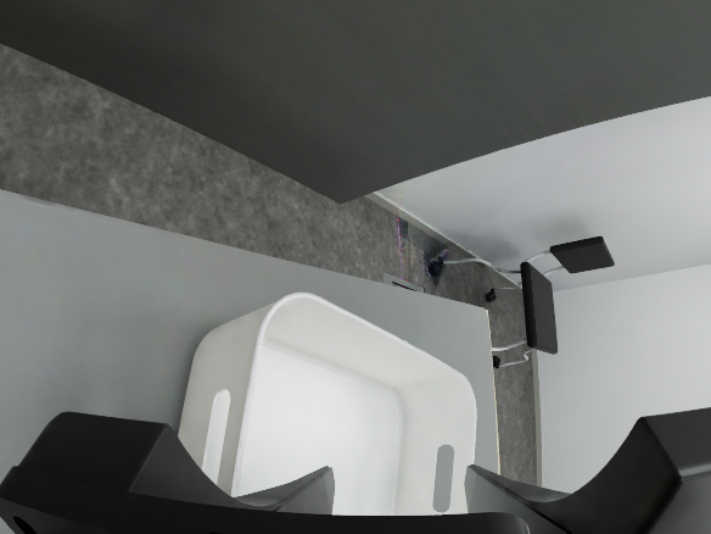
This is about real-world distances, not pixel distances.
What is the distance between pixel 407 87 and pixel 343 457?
0.956 m

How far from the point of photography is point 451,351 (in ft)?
1.997

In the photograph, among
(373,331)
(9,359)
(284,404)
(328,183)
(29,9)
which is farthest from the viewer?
(328,183)

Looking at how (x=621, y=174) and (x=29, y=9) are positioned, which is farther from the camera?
(x=621, y=174)

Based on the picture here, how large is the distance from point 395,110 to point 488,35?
1.180ft

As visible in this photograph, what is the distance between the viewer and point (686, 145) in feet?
4.348

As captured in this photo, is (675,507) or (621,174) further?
(621,174)

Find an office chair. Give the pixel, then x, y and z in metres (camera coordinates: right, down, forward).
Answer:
(535, 324), at (0.831, 0.263, 1.933)

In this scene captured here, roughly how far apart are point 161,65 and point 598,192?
5.752ft

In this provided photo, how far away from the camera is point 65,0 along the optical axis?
72.1 centimetres

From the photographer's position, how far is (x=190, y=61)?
97.4 cm

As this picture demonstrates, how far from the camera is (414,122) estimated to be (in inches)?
48.54

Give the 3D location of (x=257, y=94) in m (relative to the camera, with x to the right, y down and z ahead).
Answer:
(-0.266, -0.460, 1.114)

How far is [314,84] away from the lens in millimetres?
1084

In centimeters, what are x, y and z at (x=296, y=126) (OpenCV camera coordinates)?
(-17.6, -41.2, 125.8)

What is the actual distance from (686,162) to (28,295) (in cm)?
200.8

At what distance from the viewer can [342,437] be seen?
0.402 meters

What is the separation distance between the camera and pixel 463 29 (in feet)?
2.892
